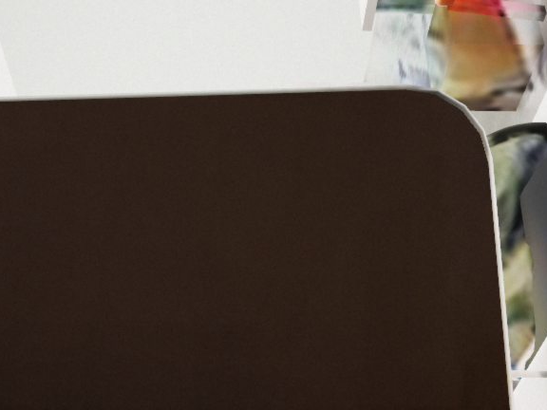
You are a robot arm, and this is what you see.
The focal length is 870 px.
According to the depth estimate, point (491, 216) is 0.104 metres from the camera.
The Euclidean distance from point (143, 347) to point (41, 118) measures 0.030 metres.
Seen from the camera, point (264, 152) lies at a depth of 0.104 metres.
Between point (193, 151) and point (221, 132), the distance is 0.004 metres.
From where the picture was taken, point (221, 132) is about 0.104 metres away.
